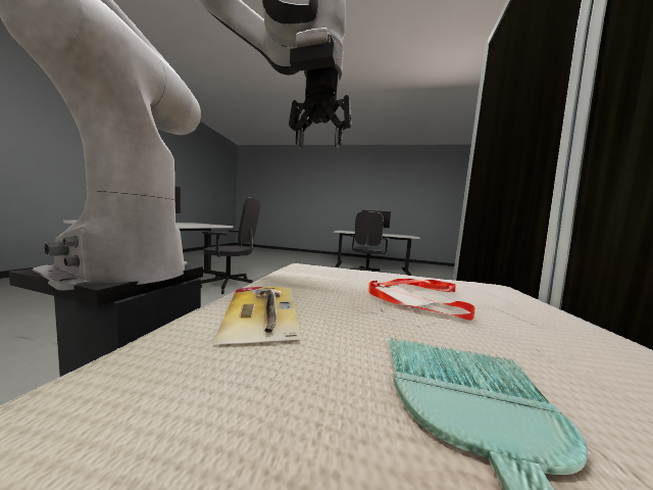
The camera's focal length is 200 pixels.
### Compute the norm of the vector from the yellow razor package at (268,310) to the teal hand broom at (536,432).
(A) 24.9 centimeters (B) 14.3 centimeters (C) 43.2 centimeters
(A)

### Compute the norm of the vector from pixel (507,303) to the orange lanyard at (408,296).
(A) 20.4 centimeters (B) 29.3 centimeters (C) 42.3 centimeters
(A)

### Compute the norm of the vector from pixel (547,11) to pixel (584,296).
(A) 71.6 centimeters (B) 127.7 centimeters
(A)

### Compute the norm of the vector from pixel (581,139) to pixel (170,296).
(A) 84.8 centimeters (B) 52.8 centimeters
(A)

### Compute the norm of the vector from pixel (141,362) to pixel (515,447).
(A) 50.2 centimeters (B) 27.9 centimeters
(B)

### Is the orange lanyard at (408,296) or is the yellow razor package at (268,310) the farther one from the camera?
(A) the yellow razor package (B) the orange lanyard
(B)

